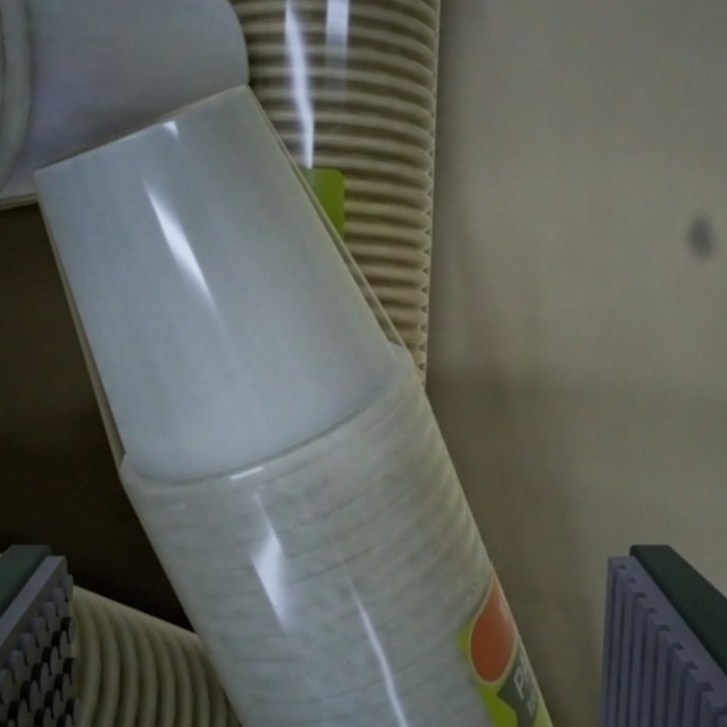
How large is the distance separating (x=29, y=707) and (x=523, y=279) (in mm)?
166

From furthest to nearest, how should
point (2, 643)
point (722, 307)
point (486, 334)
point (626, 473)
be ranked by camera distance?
point (486, 334) → point (626, 473) → point (722, 307) → point (2, 643)

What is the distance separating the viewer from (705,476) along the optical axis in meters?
0.225

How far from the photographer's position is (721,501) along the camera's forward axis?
0.735 feet

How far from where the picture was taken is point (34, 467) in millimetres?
222

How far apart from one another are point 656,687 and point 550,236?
0.148 m

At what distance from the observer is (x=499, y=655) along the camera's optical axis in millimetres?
179

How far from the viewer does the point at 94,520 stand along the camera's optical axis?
23.2 centimetres

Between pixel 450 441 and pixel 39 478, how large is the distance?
4.02 inches

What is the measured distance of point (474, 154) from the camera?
25.2 centimetres

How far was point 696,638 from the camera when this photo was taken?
4.13 inches

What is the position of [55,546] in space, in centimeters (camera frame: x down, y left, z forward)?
(3.8, 6.5, 22.6)

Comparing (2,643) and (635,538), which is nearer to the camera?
(2,643)

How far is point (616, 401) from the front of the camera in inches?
9.34

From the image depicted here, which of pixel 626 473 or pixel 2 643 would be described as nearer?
pixel 2 643

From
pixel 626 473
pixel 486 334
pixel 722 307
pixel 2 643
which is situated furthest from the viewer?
pixel 486 334

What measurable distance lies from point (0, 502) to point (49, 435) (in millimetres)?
17

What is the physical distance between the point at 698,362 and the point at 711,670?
0.132m

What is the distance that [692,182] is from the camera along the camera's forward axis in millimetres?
217

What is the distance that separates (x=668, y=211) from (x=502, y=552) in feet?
0.307

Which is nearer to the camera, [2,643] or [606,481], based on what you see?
[2,643]

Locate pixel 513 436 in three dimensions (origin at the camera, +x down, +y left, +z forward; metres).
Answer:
(0.017, -0.036, 0.259)

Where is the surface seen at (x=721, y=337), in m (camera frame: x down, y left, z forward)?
(-0.005, -0.071, 0.218)
